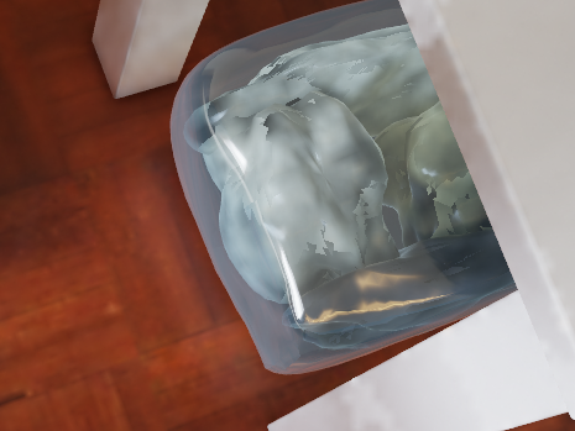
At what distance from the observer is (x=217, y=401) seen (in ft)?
2.930

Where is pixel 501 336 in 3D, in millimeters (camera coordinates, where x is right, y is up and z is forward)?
(77, -44, 498)

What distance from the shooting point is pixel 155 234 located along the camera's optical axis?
2.991ft

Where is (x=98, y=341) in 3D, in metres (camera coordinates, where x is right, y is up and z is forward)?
(-0.119, -0.079, 0.887)

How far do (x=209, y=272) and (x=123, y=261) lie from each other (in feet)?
0.184

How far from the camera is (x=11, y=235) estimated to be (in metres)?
0.892

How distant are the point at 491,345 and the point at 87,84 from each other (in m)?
0.485

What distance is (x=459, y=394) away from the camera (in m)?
0.556

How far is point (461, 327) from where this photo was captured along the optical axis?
1.743ft

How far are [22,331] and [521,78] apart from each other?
1.787 ft

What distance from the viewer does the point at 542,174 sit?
0.393m

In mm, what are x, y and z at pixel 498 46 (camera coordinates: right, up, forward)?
(61, 49, 400)

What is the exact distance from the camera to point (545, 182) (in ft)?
1.288

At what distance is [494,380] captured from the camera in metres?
0.518

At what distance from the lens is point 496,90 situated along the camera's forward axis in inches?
15.61
